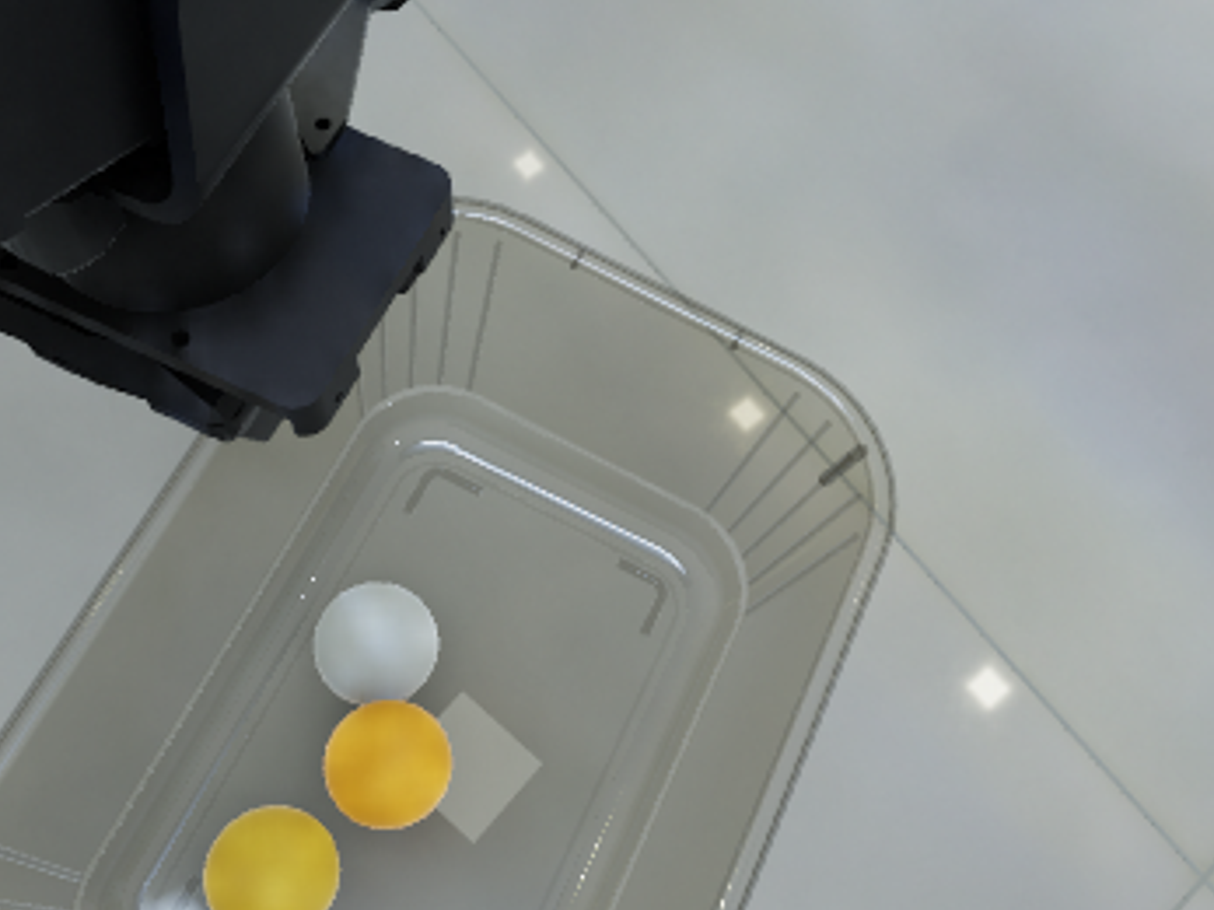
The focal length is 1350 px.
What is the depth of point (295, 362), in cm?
26.7
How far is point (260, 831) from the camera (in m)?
0.402
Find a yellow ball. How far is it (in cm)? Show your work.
Pixel: (288, 883)
Opposite edges: (210, 905), (333, 843)
Size in the image = sqrt((333 - 210)^2 + (905 - 843)^2) = 138 px
Physical size: about 3.9 cm
Distance from the camera = focal length * physical size / size in the image = 1350 * 3.9 / 138 = 38.2 cm
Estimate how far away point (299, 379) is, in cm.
26.5
